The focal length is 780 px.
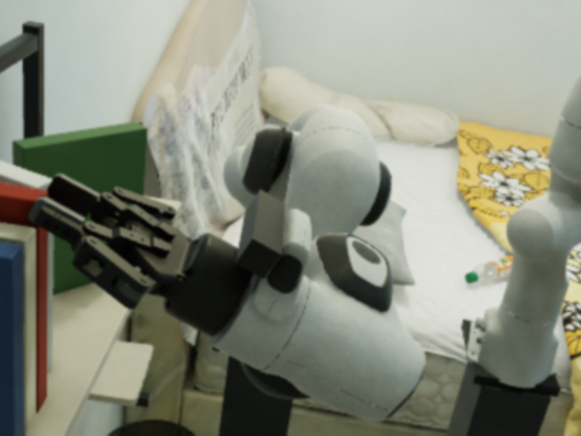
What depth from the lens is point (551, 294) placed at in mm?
1446

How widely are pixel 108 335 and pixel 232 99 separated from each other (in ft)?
6.03

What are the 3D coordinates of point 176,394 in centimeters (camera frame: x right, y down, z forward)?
(-31.4, 48.5, 216.1)

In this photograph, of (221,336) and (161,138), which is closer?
(221,336)

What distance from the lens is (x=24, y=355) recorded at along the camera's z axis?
63.6cm

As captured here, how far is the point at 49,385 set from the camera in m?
0.73

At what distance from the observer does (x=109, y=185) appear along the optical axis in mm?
855

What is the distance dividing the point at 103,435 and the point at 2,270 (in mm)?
1569

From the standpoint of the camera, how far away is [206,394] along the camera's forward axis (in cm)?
220.6

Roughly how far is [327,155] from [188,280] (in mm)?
340

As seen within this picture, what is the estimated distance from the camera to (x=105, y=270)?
1.898ft

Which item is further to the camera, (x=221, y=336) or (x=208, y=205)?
(x=208, y=205)

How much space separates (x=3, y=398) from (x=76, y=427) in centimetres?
117.1

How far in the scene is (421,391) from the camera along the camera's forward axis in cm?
214.0

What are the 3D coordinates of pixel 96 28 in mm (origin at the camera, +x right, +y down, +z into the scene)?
(-343, -335, 1391)

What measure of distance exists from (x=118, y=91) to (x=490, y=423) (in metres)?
1.01

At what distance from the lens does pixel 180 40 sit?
2.00 meters

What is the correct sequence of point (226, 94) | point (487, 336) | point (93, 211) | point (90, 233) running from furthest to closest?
point (226, 94) → point (487, 336) → point (93, 211) → point (90, 233)

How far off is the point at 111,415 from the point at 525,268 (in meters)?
1.20

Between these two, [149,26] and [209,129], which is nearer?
[149,26]

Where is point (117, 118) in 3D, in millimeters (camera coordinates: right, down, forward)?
(-361, -207, 1640)

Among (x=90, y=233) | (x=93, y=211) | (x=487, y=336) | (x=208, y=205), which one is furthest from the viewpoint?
(x=208, y=205)

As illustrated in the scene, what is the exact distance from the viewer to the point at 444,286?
2.21m
